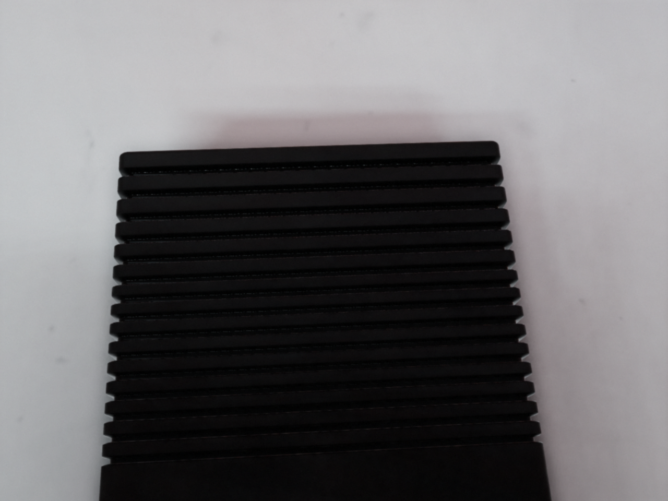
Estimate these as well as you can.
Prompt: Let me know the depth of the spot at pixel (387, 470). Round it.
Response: approximately 10 cm

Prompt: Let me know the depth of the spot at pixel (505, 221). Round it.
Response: approximately 11 cm

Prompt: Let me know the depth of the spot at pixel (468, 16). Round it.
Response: approximately 16 cm

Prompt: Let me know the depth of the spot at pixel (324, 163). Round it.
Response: approximately 12 cm

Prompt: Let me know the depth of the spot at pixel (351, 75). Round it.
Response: approximately 15 cm

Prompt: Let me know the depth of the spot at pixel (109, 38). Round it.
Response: approximately 15 cm

